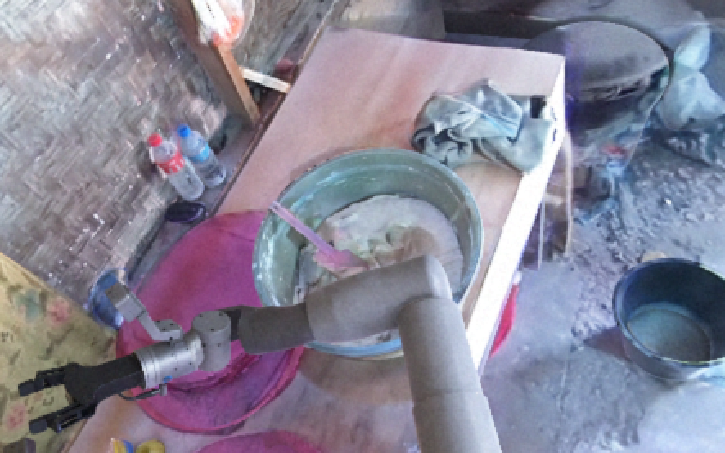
Between the dough bowl at (x=328, y=187) and point (x=324, y=347), the distance is 37.2cm.
The distance from the clear bottle at (x=184, y=172) to the dark bucket at (x=707, y=319) is 160.3cm.
Of the clear bottle at (x=184, y=172) and the pink mat at (x=205, y=408), the camera is closer to the pink mat.
In camera coordinates, the grey cloth at (x=449, y=134) has a depth of 127.4cm.
Comparing how far the dark bucket at (x=707, y=319) and point (x=441, y=151) are from the camera, the farther is the dark bucket at (x=707, y=319).
The pink plastic spatula at (x=339, y=270) lies at roughly 118.1cm from the camera.
